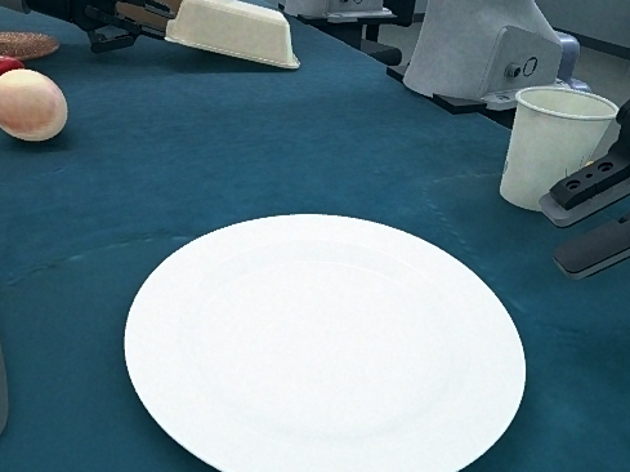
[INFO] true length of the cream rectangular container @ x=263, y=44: 0.152 meters.
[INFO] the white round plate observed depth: 0.264 meters.
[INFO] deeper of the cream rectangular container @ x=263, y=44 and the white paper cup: The cream rectangular container.
